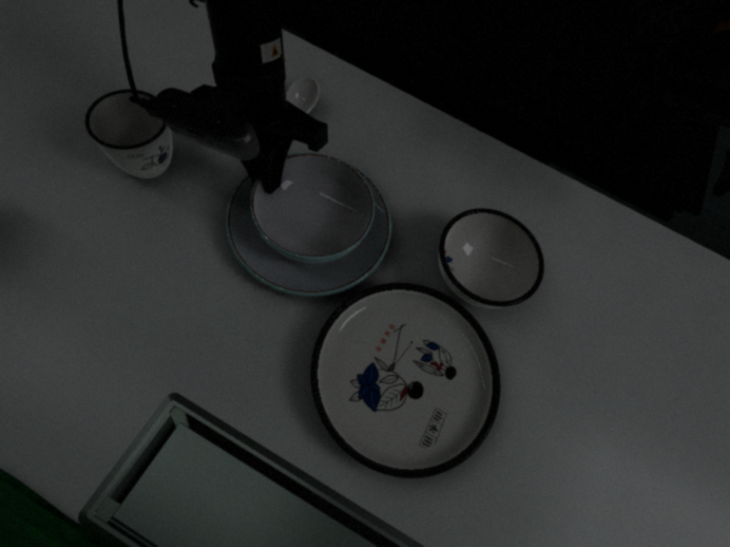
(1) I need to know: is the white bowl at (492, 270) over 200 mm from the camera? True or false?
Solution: true
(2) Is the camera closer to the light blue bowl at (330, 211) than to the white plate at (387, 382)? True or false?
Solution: false
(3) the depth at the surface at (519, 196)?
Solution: around 567 mm
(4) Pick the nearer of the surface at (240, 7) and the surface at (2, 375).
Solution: the surface at (240, 7)
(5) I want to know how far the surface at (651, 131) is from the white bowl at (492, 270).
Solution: around 302 mm
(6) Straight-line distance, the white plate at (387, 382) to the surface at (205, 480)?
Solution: around 184 mm
